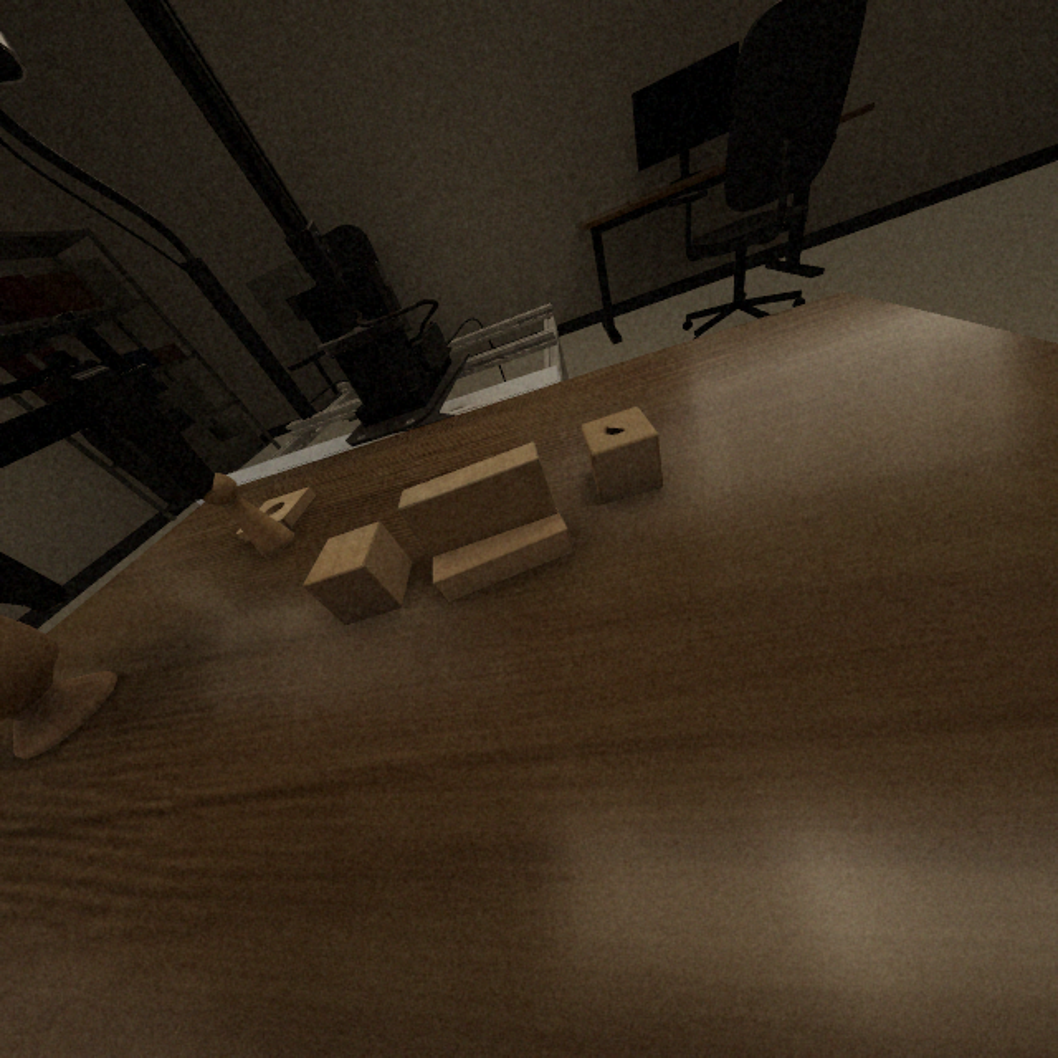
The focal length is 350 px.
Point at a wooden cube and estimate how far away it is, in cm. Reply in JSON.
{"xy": [359, 561], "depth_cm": 14.5}
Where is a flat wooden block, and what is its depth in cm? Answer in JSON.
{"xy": [534, 548], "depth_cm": 14.5}
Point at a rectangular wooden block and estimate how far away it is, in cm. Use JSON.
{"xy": [447, 518], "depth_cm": 14.4}
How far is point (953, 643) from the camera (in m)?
0.087
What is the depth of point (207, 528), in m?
0.326
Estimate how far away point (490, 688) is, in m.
0.118
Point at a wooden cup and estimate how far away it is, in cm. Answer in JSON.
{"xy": [35, 708], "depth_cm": 16.7}
